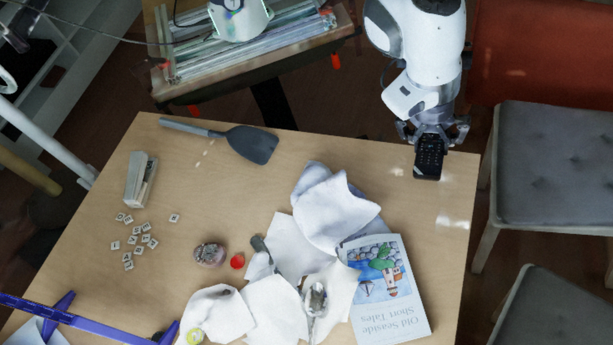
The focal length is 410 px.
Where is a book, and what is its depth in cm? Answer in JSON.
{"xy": [385, 301], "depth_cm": 73.9}
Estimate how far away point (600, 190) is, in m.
1.07
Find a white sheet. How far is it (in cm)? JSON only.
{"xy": [269, 297], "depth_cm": 76.3}
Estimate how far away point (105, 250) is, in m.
0.91
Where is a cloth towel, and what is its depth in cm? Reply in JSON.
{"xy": [339, 215], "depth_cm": 83.3}
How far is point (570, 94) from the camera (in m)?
1.40
